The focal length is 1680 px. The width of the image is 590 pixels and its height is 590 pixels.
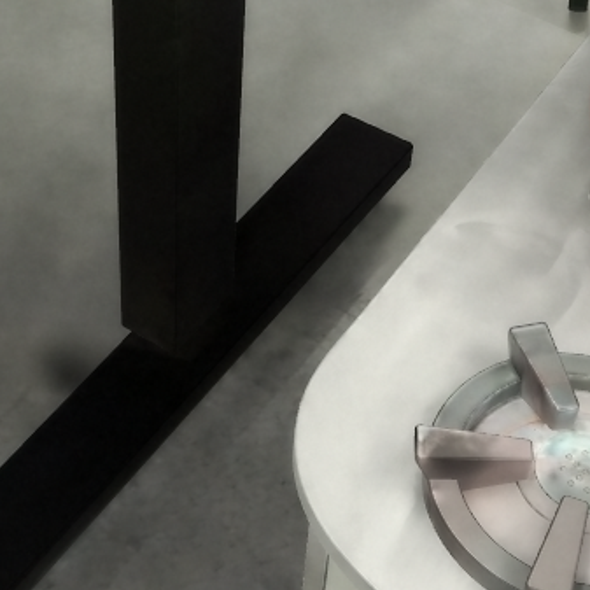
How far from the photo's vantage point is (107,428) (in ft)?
3.847

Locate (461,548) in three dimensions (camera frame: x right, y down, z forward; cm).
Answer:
(6.6, 10.1, 68.5)

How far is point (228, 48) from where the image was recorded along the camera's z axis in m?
1.064

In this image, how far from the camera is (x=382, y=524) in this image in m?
0.702

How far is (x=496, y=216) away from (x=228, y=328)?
0.447m

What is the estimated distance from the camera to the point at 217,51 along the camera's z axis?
1053 mm

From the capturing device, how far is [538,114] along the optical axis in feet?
2.868

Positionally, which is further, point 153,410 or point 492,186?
point 153,410

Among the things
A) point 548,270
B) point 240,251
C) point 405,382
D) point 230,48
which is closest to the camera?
point 405,382

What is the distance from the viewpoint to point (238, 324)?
48.99 inches

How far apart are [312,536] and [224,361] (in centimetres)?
39.8

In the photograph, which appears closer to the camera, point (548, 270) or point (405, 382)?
point (405, 382)

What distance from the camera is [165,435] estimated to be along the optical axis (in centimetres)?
119.5

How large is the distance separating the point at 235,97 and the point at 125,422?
0.802ft

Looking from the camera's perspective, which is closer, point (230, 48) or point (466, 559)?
point (466, 559)

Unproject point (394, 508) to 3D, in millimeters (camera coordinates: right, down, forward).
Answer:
(41, 88, 708)

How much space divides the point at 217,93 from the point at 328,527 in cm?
44.8

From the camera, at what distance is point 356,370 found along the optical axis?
75.5 cm

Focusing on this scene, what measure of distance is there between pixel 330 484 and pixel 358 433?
3.0 centimetres

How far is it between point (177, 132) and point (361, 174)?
1.088ft

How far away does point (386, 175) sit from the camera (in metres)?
1.364

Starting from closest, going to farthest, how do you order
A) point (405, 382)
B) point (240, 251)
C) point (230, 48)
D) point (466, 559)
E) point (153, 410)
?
point (466, 559) → point (405, 382) → point (230, 48) → point (153, 410) → point (240, 251)

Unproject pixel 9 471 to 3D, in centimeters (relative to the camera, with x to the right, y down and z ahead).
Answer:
(-19.5, 12.1, 114.2)
